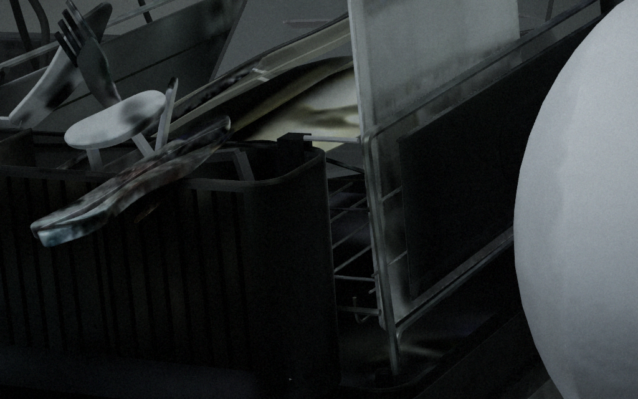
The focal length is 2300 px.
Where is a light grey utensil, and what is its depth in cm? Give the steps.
Pixel: (127, 126)
Edges: (83, 149), (152, 90)
Apparent size = √((152 - 83)² + (149 - 90)²) = 91 px
True size ≈ 4.1 cm
Distance = focal length × true size / apparent size = 2300 × 4.1 / 91 = 103.6 cm
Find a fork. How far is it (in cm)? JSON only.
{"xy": [96, 65], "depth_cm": 108.4}
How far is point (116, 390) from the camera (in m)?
1.074
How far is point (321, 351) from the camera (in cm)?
105.1
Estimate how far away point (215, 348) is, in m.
1.040
